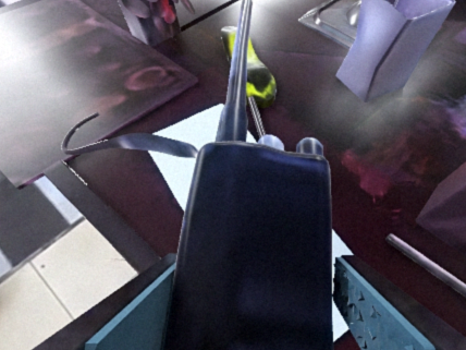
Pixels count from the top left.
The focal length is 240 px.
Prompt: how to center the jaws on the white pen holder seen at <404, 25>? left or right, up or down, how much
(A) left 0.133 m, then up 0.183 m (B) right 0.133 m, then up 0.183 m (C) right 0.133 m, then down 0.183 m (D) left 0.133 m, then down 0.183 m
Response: B

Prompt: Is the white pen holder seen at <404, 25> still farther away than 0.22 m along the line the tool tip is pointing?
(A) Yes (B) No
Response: B

